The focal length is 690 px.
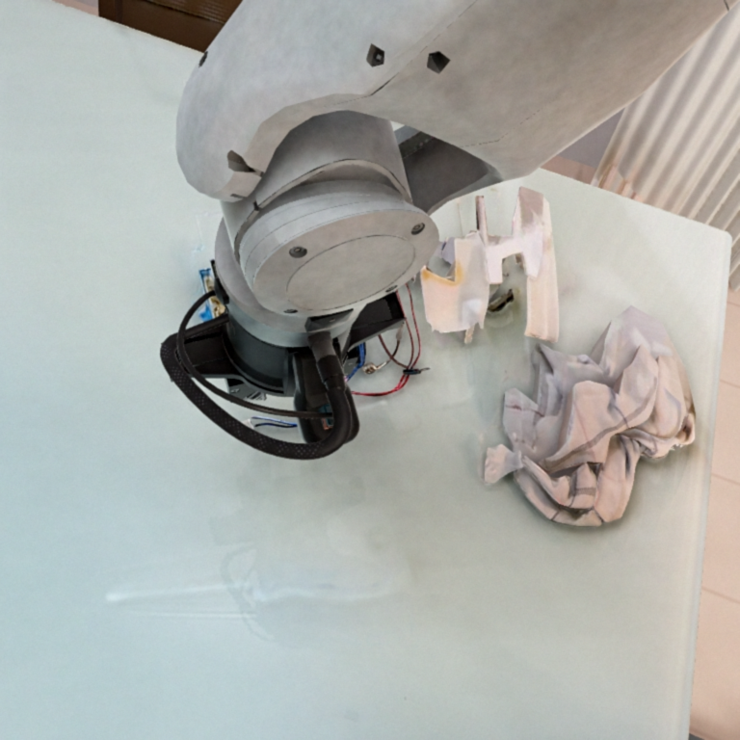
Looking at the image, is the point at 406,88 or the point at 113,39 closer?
the point at 406,88

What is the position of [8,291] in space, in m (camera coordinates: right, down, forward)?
(-0.310, -0.067, 0.592)

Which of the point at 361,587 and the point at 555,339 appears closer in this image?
the point at 361,587

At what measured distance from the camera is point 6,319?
576mm

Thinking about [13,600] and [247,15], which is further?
[13,600]

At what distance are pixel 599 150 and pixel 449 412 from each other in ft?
5.386

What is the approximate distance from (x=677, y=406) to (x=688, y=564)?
12.1cm

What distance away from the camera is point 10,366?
552mm

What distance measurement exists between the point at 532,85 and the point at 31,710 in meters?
0.444

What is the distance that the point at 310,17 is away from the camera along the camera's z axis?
0.202m

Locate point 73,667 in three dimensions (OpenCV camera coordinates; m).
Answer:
(-0.187, 0.188, 0.436)

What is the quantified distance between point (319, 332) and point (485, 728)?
11.20 inches

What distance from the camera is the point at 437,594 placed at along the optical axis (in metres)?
0.483

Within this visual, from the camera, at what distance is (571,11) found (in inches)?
7.06

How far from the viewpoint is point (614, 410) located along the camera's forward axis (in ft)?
1.703

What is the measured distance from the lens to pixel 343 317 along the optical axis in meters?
0.306

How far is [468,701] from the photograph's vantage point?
1.466ft
